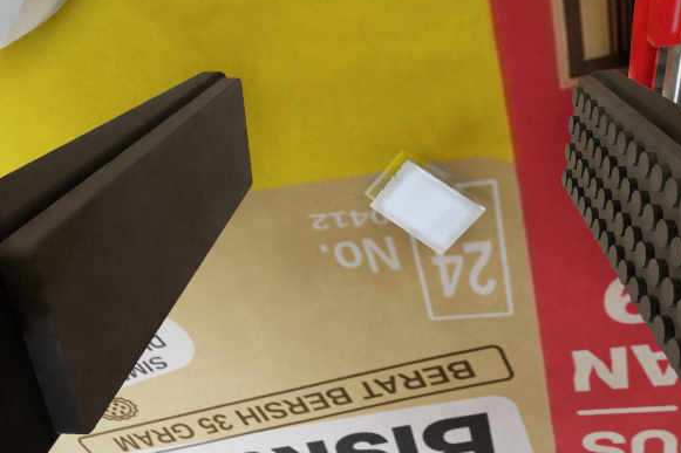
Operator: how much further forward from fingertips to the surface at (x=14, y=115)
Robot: about 3.7 centimeters
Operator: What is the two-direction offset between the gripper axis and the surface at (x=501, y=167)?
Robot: right 2.3 centimeters and down 1.9 centimeters
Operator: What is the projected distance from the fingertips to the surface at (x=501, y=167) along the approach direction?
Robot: about 2.9 centimeters
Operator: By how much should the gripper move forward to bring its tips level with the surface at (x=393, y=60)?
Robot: about 2.8 centimeters
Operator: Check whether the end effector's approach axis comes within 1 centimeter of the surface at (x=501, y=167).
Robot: no
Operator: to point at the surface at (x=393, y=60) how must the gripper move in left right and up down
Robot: left 0.3 centimeters and up 0.7 centimeters
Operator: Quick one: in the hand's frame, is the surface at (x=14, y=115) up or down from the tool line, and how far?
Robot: down 1.0 centimeters
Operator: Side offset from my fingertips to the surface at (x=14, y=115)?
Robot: left 10.1 centimeters
